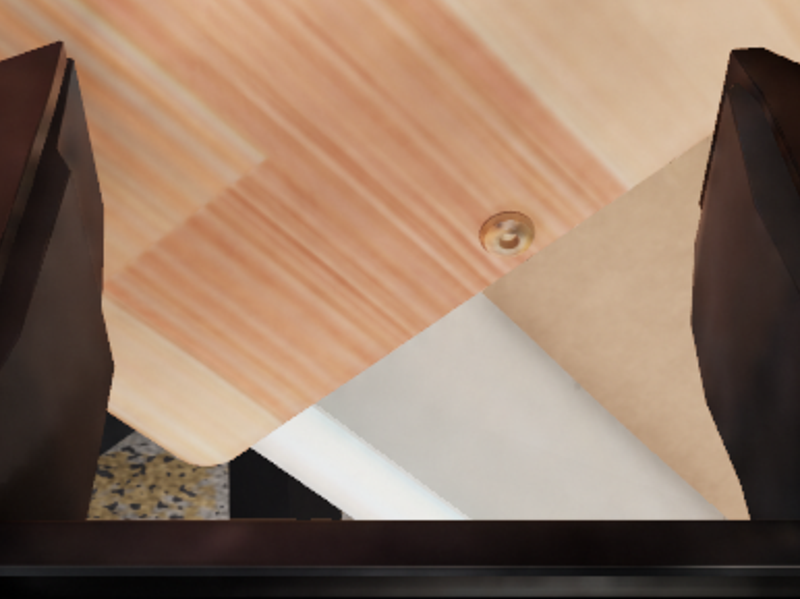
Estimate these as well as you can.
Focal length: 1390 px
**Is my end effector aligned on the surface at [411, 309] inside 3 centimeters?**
No

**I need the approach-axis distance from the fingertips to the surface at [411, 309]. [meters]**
Roughly 0.042 meters ahead of the tips.

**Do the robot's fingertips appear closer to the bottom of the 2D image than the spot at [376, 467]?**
No.

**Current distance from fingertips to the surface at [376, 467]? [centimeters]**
Approximately 12.2 centimeters.

